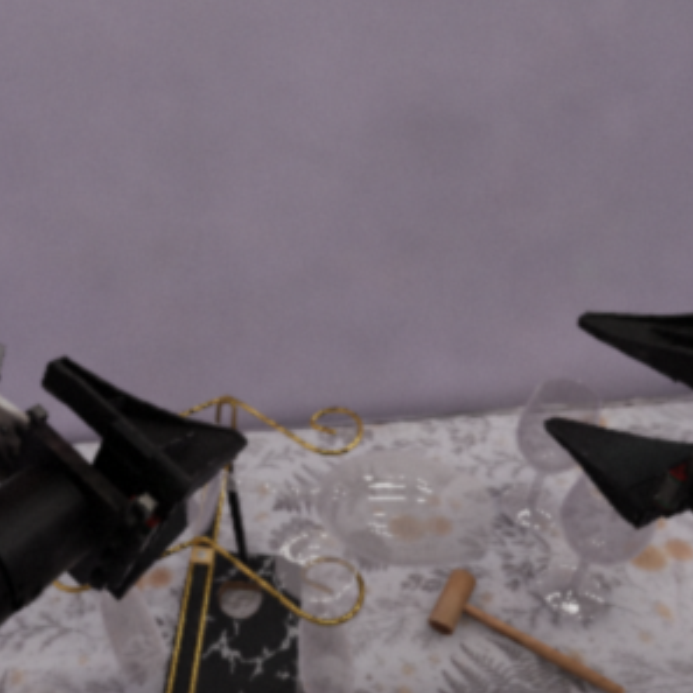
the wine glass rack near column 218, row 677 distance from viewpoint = 65 cm
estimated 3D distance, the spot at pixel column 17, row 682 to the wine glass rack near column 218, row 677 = 24 cm
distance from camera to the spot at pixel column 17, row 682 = 63 cm
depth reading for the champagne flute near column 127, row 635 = 53 cm
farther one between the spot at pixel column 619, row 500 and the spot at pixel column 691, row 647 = the spot at pixel column 691, row 647
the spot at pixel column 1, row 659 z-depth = 65 cm
